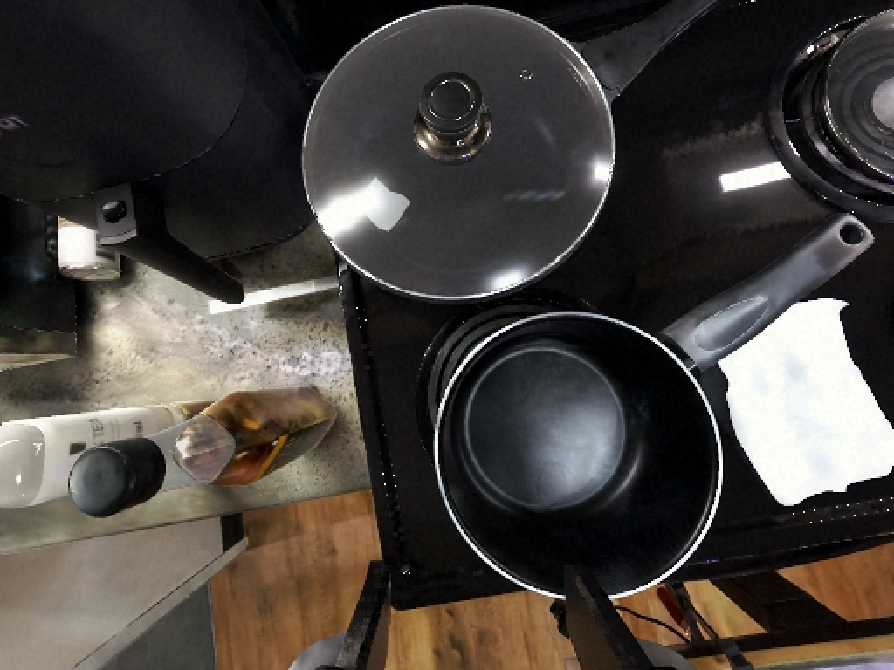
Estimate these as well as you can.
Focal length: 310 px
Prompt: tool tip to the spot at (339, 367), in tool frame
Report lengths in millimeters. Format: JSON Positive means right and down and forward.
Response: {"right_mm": -143, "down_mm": -70, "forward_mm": 268}

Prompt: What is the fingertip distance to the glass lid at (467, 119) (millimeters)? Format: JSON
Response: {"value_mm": 261}

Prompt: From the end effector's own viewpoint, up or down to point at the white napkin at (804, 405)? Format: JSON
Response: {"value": "up"}

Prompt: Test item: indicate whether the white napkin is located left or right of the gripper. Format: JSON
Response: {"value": "right"}

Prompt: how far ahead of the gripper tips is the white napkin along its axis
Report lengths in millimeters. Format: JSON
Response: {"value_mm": 178}

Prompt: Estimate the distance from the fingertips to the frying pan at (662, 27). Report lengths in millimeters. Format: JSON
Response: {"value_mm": 413}

